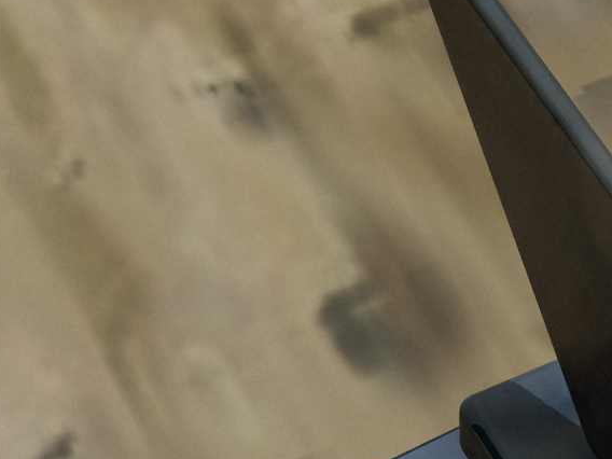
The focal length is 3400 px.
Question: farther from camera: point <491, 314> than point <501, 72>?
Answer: yes

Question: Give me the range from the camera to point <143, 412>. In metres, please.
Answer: 2.27 meters

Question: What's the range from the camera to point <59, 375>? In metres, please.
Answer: 2.29 meters

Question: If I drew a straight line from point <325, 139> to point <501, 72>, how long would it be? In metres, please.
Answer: 1.48 meters

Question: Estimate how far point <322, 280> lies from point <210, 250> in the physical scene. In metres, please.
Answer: 0.08 meters

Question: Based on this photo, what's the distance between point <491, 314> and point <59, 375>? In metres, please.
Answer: 0.30 meters

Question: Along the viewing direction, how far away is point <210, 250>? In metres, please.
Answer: 2.36 meters

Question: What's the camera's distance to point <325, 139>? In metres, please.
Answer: 2.42 meters

